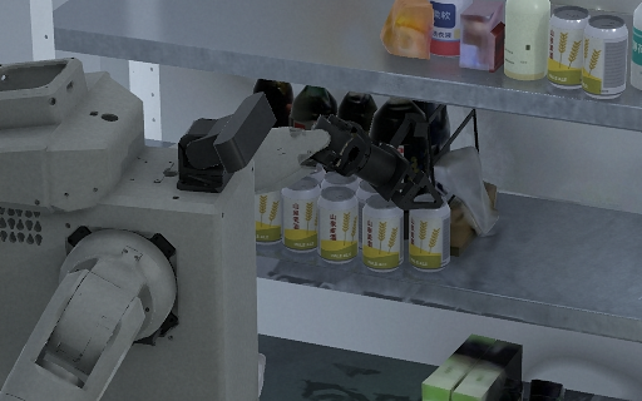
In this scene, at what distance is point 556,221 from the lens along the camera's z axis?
4.05 metres

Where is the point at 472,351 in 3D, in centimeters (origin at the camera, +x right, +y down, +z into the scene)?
(25.9, 25.9, 409.3)

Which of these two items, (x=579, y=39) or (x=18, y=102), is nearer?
(x=18, y=102)

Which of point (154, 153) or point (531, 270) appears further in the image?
point (531, 270)

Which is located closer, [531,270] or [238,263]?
[238,263]

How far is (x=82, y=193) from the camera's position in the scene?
314.5 cm

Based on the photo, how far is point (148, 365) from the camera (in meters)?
3.25

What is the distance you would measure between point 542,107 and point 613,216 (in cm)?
49.1

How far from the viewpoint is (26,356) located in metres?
3.03

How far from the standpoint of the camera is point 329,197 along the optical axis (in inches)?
152.61

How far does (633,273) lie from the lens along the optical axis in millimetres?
3865

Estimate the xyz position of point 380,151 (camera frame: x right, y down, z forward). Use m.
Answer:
(0.094, -0.078, 3.764)

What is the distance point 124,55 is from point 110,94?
2.012ft

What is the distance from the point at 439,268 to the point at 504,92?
36.4 cm

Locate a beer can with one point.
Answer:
(435, 232)

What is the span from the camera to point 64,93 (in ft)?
10.43

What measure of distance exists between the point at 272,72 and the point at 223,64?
3.34 inches

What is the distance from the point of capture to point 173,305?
3.21 meters
